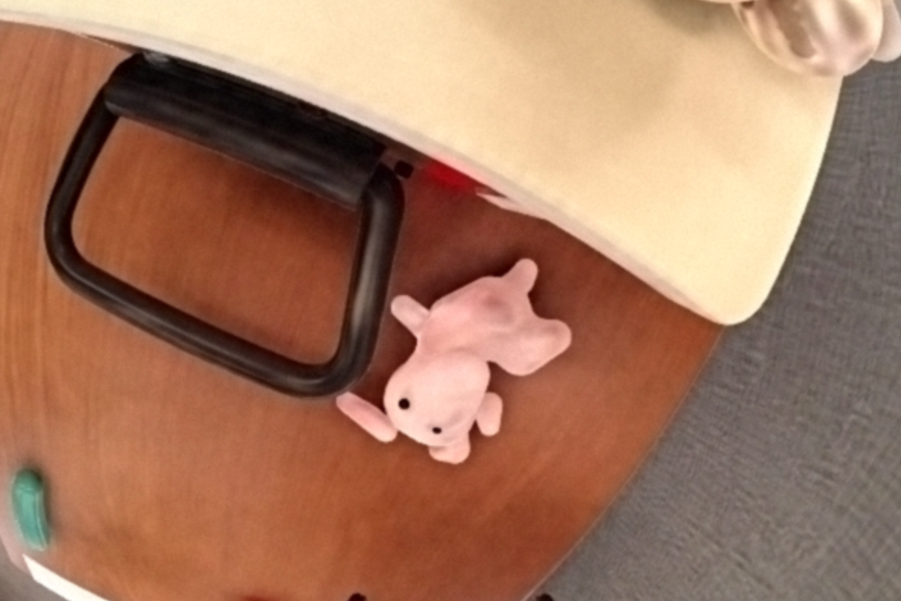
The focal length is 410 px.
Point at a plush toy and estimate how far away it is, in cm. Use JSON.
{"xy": [428, 402], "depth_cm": 11.5}
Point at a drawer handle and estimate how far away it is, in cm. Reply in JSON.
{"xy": [221, 114], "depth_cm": 6.2}
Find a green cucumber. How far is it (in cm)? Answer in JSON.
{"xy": [25, 495], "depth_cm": 12.0}
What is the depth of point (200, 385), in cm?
13.5
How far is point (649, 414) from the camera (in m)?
0.17
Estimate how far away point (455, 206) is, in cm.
12.7
